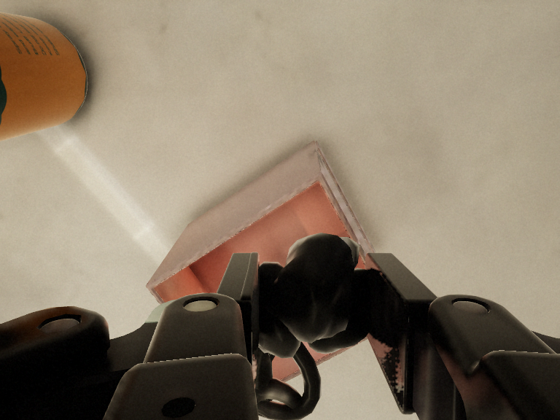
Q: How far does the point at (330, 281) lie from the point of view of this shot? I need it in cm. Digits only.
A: 8.4
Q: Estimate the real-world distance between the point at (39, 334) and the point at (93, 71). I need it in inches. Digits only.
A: 6.7
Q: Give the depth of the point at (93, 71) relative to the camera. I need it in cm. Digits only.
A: 18.8
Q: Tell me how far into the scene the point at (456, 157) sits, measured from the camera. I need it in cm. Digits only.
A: 20.1
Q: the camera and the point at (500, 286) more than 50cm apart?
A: no
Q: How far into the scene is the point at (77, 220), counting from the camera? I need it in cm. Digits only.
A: 21.5
